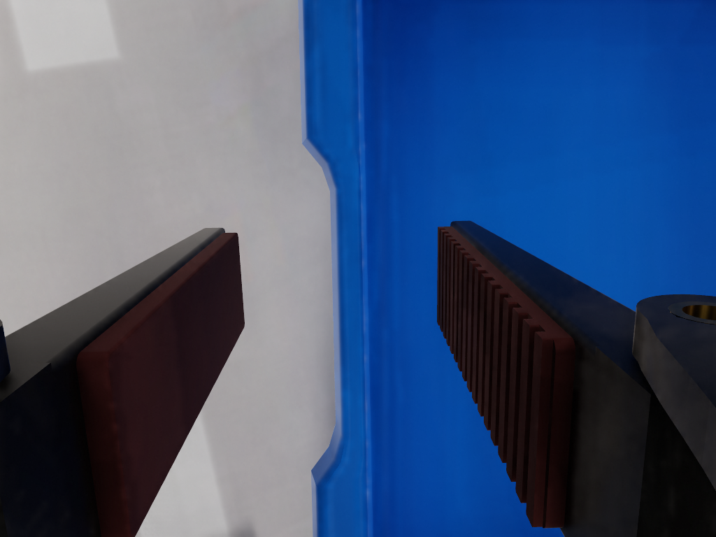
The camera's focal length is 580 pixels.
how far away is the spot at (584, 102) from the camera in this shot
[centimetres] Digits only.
23.1
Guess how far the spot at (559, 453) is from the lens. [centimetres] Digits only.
5.9
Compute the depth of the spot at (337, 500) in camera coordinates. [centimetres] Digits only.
14.5
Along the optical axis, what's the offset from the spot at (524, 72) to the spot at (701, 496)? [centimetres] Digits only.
-18.2
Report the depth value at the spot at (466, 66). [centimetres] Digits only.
22.1
